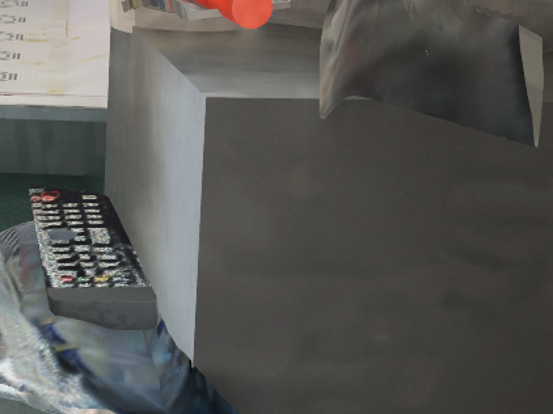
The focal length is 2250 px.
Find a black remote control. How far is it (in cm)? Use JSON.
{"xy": [97, 282], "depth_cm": 109.7}
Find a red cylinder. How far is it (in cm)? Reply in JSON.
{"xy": [257, 3], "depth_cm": 101.5}
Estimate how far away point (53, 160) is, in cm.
150.1
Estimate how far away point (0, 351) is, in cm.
106.7
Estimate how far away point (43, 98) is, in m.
1.468
